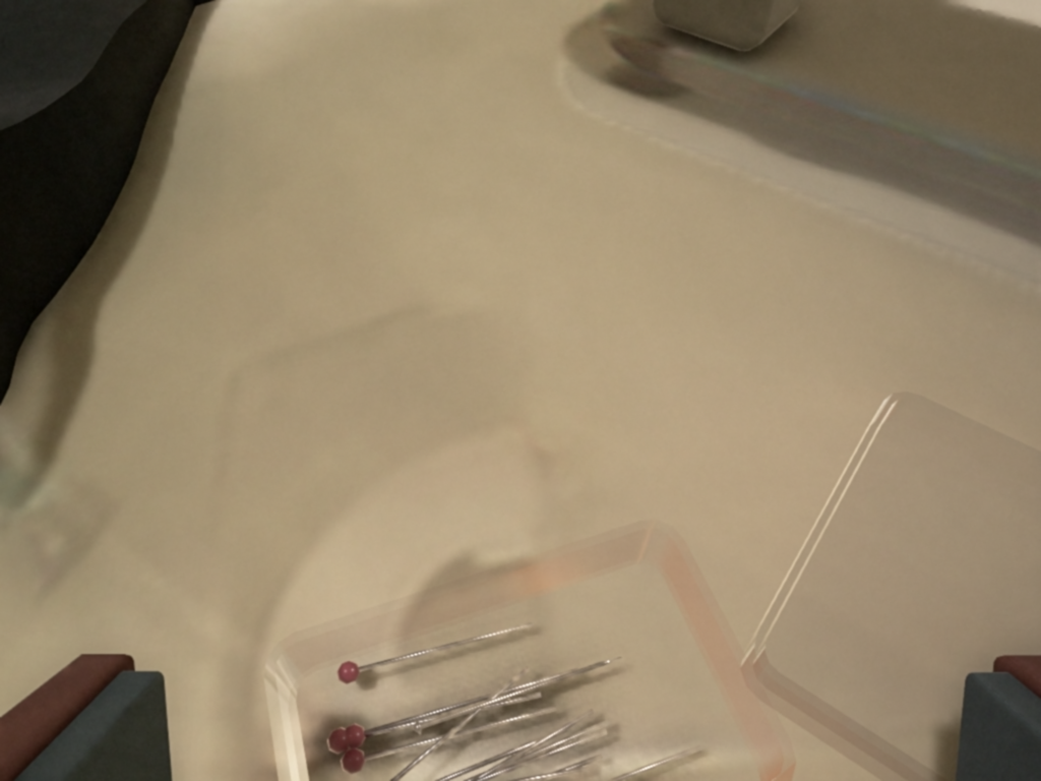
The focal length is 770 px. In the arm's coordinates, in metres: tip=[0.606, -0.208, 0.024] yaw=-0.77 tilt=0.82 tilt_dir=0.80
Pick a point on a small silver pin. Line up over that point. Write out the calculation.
Small silver pin: at (464, 711)
Where the gripper would land: (552, 773)
Error right in the image ≈ -0.010 m
Error up in the image ≈ 0.006 m
Image right, in the arm's axes = (cos(yaw), sin(yaw)) = (cos(-0.77), sin(-0.77)) = (0.718, -0.696)
Image up, in the arm's axes = (-sin(yaw), cos(yaw)) = (0.696, 0.718)
Move = error right · image right + error up · image up = -0.010 · (0.718, -0.696) + 0.006 · (0.696, 0.718) = (-0.003, 0.011) m
Target = tip + move = (0.606, -0.208) + (-0.003, 0.011) = (0.603, -0.197) m
Length of the move = √((-0.003)² + 0.011²) = 0.011 m
Lined up already (within 0.02 m)? 0.011 < 0.02, so yes
